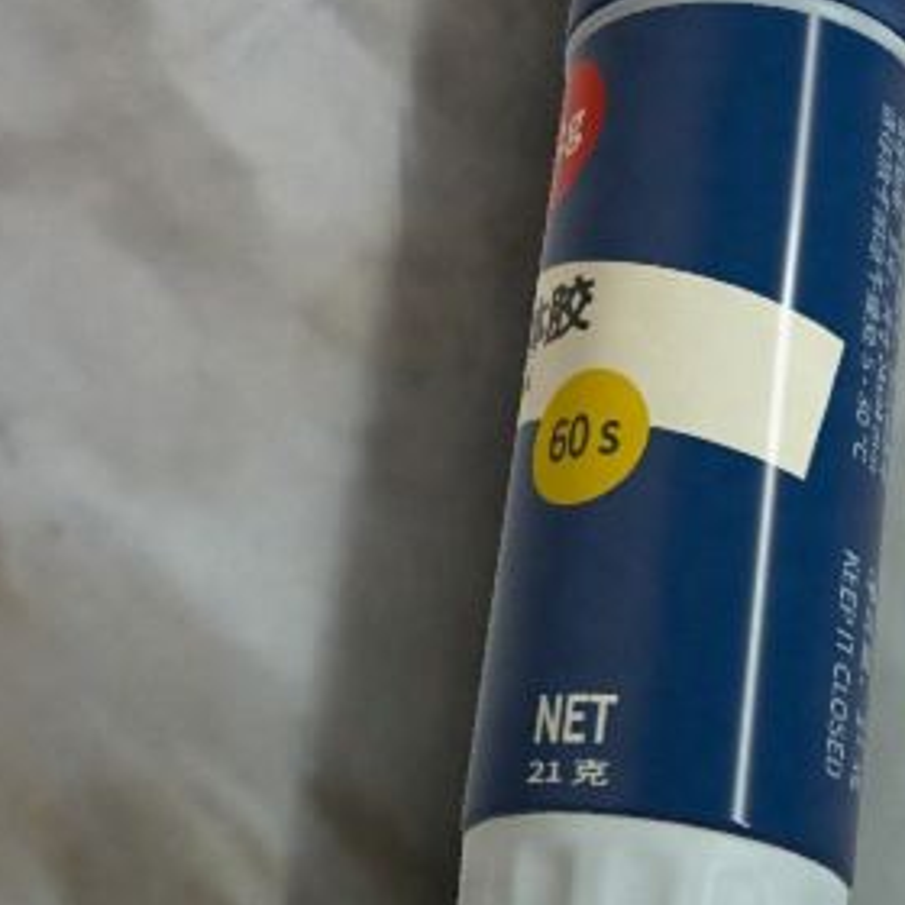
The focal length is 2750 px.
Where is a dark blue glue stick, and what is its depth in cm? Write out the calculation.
Pixel: (589, 764)
Edge pixels: (514, 463), (885, 496)
Apparent size = √((885 - 514)² + (496 - 463)²) = 372 px
True size ≈ 2.4 cm
Depth = focal length · true size / apparent size = 2750 · 2.4 / 372 = 17.7 cm
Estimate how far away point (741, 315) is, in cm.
17.8
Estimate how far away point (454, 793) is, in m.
0.189
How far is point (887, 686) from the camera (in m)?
0.198
